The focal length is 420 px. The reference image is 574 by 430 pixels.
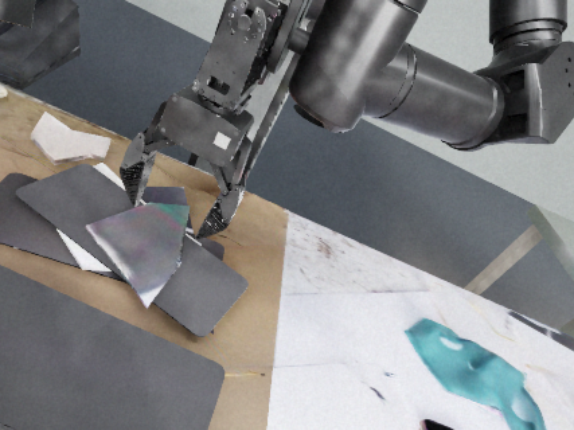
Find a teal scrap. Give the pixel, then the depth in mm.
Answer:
(492, 378), 618 mm

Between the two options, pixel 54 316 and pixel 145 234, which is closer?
pixel 54 316

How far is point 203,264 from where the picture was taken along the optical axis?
529 mm

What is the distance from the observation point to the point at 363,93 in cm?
36.6

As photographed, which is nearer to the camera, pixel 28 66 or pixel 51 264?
pixel 51 264

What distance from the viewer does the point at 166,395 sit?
0.348 meters

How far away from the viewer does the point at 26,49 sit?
887mm

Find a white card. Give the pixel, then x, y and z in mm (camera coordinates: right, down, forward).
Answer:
[78, 251], at (-236, 42, 463)

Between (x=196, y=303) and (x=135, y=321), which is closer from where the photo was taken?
(x=135, y=321)

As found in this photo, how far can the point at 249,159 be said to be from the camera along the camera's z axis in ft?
3.274

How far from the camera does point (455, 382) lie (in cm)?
60.4

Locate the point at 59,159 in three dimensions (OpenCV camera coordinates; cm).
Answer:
(-31.2, -7.6, 56.0)

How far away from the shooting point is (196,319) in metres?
0.464

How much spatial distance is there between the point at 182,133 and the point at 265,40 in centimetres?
12.5

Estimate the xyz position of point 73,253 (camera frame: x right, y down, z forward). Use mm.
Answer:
(-241, 43, 460)

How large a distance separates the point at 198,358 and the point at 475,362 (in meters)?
0.462

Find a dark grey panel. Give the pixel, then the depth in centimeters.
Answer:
(57, 198), 50.2 centimeters

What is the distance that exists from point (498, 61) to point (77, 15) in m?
0.999

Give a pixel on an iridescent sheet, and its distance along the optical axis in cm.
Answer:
(145, 262), 48.6 cm

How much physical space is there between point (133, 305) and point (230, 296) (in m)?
0.114

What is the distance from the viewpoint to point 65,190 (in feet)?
1.698
